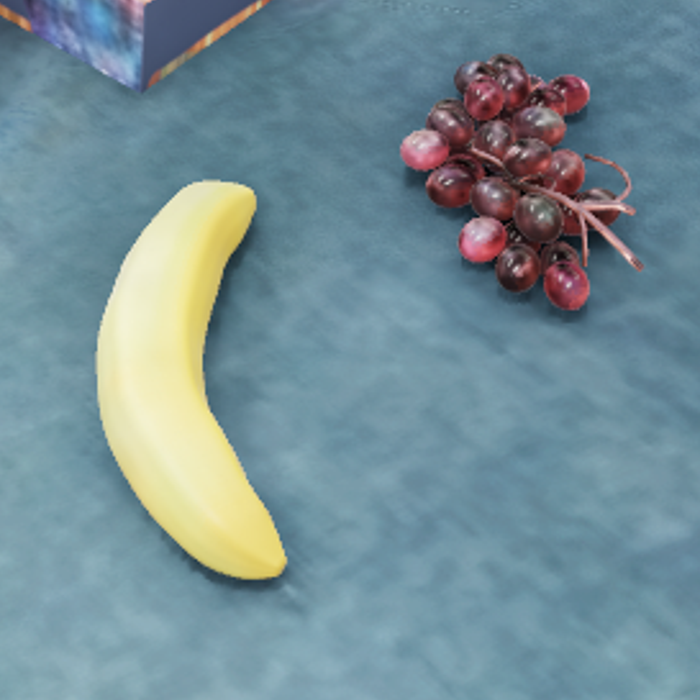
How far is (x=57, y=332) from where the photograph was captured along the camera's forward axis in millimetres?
710

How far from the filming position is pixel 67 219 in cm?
75.1

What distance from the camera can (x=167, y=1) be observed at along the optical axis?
2.580 ft

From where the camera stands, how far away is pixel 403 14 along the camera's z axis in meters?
0.870

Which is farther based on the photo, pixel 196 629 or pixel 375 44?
pixel 375 44

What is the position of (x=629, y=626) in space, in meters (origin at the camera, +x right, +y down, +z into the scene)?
(0.093, 0.092, 0.654)

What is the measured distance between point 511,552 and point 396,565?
0.041m

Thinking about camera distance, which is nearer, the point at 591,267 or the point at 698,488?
the point at 698,488

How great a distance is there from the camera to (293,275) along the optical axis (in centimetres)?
74.7

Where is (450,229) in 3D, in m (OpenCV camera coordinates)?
(0.040, -0.049, 0.776)

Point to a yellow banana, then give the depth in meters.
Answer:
[188, 242], 0.701 meters

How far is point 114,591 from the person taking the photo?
2.082 ft

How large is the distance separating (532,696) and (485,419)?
0.117 meters

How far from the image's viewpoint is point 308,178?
2.581 feet

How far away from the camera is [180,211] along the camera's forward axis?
0.716 metres

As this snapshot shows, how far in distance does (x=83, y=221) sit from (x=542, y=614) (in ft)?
0.786

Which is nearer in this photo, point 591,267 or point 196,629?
point 196,629

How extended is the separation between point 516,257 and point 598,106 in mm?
132

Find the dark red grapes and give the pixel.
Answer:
(480, 83)
